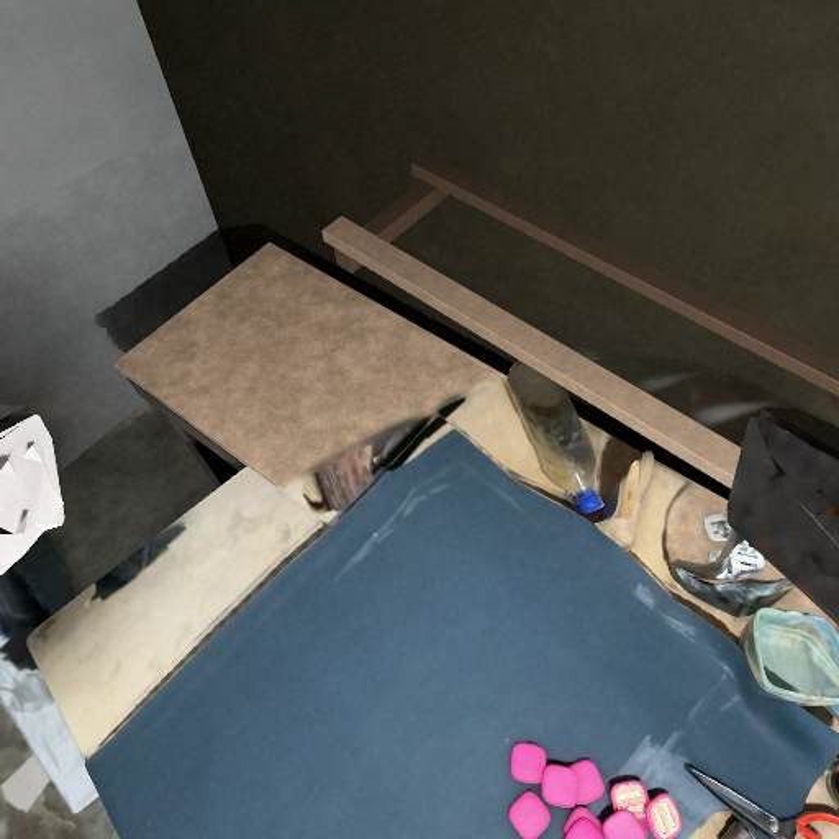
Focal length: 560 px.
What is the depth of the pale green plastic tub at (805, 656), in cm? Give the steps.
Physical span ≈ 10.4 cm
Edges: (789, 609), (789, 700)
Apparent span = 700 − 609 = 91 px
Depth = focal length × physical span / apparent span = 560 × 10.4 / 91 = 64.0 cm
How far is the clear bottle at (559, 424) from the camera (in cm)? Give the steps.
Physical span ≈ 7.6 cm
Edges: (531, 439), (578, 415)
Apparent span = √((578 − 531)² + (439 − 415)²) = 53 px
Depth = focal length × physical span / apparent span = 560 × 7.6 / 53 = 80.3 cm
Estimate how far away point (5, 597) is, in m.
1.212
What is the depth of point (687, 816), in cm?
61.6
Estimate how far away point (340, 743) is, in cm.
66.6
